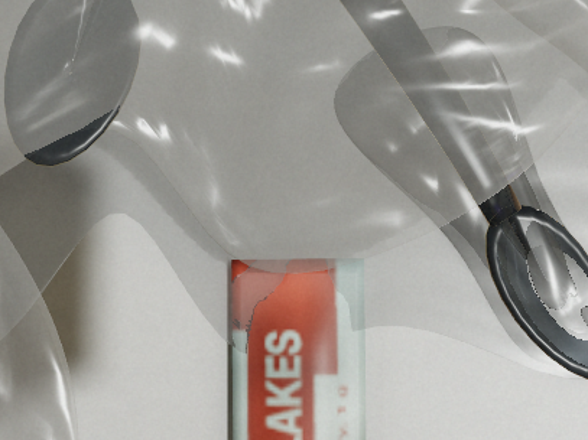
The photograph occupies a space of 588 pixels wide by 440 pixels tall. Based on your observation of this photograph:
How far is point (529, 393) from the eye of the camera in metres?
0.197

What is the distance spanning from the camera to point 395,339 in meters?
0.196

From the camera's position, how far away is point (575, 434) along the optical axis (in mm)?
197

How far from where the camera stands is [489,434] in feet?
0.642

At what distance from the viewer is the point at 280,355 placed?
0.623ft

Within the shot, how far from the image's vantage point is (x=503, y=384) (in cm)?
19.7

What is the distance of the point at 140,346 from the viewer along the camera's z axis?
19.1 cm
